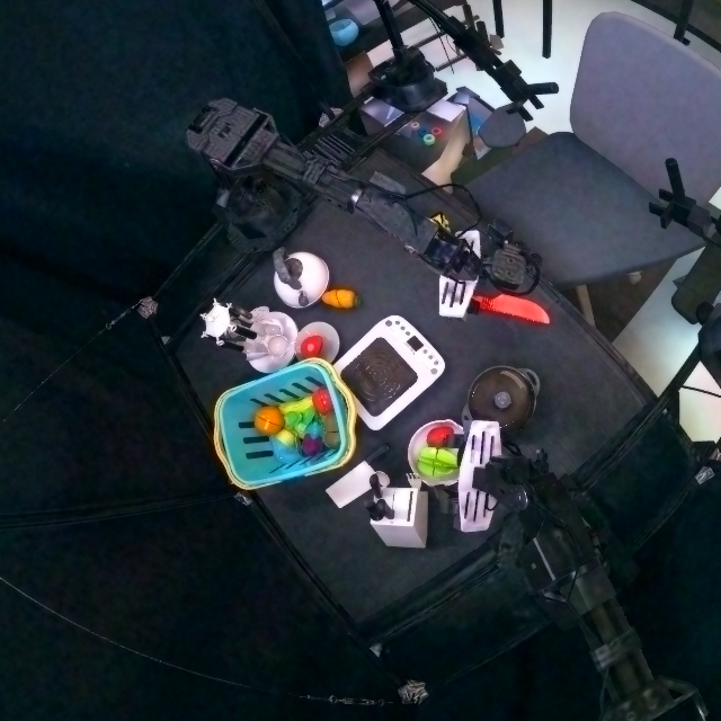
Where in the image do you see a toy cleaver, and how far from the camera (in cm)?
(356, 481), 67.8 cm

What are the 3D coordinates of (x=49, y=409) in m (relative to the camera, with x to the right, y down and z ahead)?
(-0.508, 0.080, 0.444)

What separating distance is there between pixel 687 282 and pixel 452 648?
3.084 ft

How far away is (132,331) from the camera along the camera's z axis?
0.82 meters

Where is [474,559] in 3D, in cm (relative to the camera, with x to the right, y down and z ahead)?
(21.1, 36.7, 58.7)

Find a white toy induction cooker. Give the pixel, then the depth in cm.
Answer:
[381,392], 66.3 cm

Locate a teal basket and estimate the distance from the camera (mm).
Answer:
(238, 402), 681 mm

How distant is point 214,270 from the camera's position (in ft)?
2.94

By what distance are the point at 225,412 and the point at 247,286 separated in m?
0.34

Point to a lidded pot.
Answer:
[500,393]

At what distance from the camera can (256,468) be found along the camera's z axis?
671 millimetres

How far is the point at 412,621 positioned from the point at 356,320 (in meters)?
0.62

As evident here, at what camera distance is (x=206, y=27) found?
0.47 m

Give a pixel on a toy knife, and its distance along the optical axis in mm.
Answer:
[512,308], 643 mm

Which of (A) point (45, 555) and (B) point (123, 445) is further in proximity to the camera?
(B) point (123, 445)

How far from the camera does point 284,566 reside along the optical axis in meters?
0.66

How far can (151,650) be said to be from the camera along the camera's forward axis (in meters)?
0.31

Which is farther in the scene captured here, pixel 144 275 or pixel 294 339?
pixel 144 275

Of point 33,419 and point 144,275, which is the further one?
point 144,275

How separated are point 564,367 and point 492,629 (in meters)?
0.52

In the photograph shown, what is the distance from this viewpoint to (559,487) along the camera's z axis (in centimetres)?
32.3

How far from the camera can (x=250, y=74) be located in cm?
62.2
